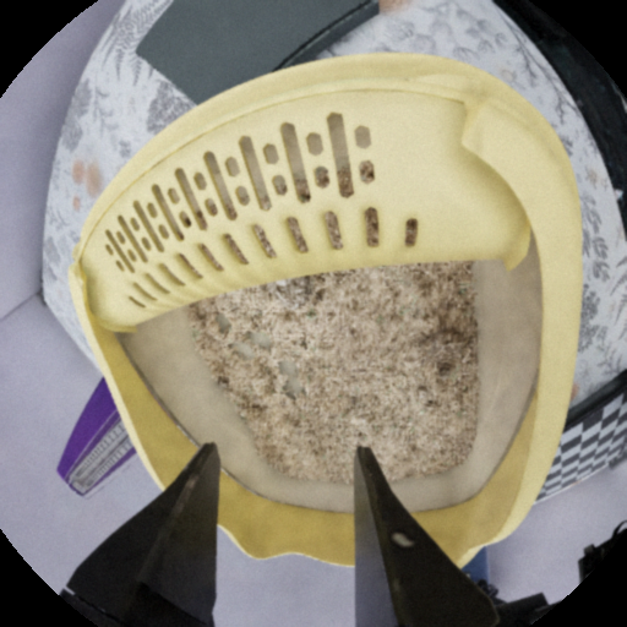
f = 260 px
Q1. How far is pixel <163, 532> from the purple metronome located at <77, 443>?
(1) 0.13 meters (2) 0.28 meters (3) 0.60 meters (4) 1.30 meters
A1. (2)

Q2. How far does the camera sit from the purple metronome located at <77, 443>?
(1) 0.31 meters (2) 0.18 meters (3) 0.11 meters
A2. (2)

Q3. Tell me: pixel <312, 186> or pixel <408, 434>, which is nearer the camera?
(1) pixel <312, 186> (2) pixel <408, 434>
A3. (1)

Q4. what is distance of pixel <284, 191> to the camera
(1) 0.16 meters (2) 0.11 meters (3) 0.35 meters (4) 0.23 meters
A4. (1)

Q5. Which of pixel <163, 532> or pixel <312, 325> is the shorter distance from the camera?
(1) pixel <312, 325> (2) pixel <163, 532>
A5. (2)

Q6. I need to know if pixel <185, 342> is closer than 0.096 meters to the camera.
(1) No (2) Yes
A6. (1)

Q7. Please report the distance between the lens and pixel <386, 208>.
(1) 0.07 meters (2) 0.04 meters
A7. (1)

Q8. Any idea how far pixel <312, 186> is from pixel <185, 342>?
(1) 0.40 meters (2) 0.20 meters
A8. (2)

